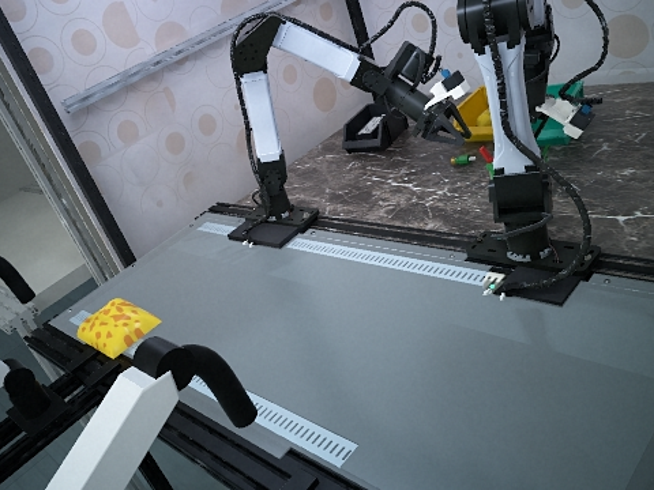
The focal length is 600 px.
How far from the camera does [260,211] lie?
144.7cm

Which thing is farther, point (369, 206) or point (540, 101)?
point (369, 206)

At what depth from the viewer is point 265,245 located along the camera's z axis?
1.33 meters

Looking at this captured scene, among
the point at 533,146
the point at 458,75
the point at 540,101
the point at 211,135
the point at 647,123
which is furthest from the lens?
the point at 211,135

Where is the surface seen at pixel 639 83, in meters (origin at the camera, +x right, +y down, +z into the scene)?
(0.732, -0.380, 1.469)

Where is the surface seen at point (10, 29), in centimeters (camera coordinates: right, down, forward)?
(-65.2, -44.5, 120.1)

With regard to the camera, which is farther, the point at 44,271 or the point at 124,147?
the point at 44,271

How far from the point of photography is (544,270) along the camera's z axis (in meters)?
0.95

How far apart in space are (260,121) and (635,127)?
777 mm

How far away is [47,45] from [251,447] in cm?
98.7

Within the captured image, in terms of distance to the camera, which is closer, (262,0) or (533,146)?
(533,146)

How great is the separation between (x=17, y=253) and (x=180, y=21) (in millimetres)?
909

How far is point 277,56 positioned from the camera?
174.2cm

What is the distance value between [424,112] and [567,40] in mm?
606

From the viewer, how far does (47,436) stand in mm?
1015

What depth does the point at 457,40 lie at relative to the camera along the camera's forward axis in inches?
70.01

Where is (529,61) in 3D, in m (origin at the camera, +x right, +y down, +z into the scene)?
(0.348, -0.316, 1.066)

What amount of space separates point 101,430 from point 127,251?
1.03m

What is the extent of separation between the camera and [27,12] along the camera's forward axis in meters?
1.24

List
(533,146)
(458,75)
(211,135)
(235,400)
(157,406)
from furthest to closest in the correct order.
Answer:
(211,135) > (458,75) > (533,146) > (235,400) > (157,406)

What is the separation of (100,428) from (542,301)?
25.69 inches

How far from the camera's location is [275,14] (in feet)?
3.95

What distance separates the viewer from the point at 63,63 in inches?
51.58
